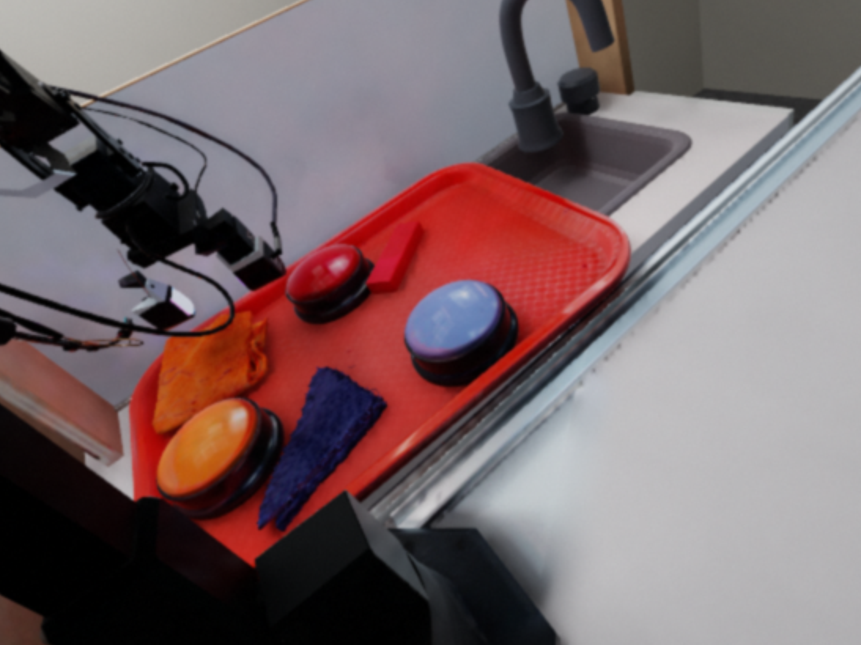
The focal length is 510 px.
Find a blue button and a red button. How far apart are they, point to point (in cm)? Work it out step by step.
Blue button: pixel (447, 351), depth ≈ 32.5 cm
Red button: pixel (334, 272), depth ≈ 43.3 cm
Offset in the image plane ≈ 12.0 cm
Depth offset = 43.3 - 32.5 = 10.8 cm
Straight-line distance = sqrt(offset in the image plane^2 + depth offset^2) = sqrt(12.0^2 + 10.8^2) = 16.1 cm
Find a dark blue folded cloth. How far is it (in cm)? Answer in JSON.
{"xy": [329, 425], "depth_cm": 33.7}
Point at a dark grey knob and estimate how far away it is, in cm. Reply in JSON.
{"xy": [587, 84], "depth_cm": 58.5}
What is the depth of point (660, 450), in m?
0.277
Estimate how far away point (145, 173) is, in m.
0.362
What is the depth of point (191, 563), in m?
0.136
